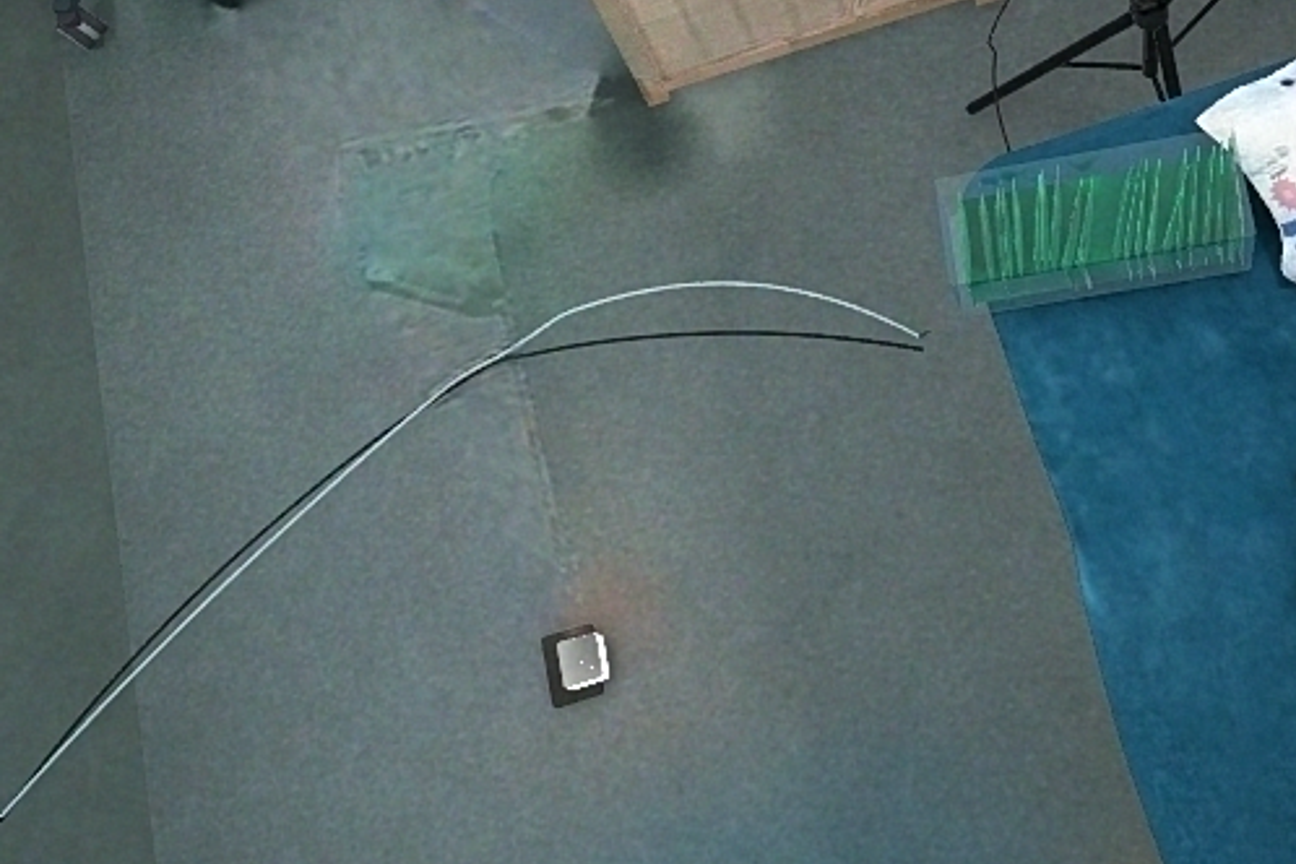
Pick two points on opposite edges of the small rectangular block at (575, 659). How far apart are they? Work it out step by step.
Physical size ≈ 9.2 cm
Edges: (570, 630), (582, 699)
Apparent size = √((582 - 570)² + (699 - 630)²) = 70 px
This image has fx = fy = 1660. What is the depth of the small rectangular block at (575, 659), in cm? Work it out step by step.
Distance = focal length × physical size / apparent size = 1660 × 9.2 / 70 = 218.2 cm
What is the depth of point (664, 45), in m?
2.332
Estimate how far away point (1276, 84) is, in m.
1.431
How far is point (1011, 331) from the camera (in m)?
1.448
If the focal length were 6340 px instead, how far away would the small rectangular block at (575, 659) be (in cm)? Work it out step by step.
Distance = focal length × physical size / apparent size = 6340 × 9.2 / 70 = 833.3 cm
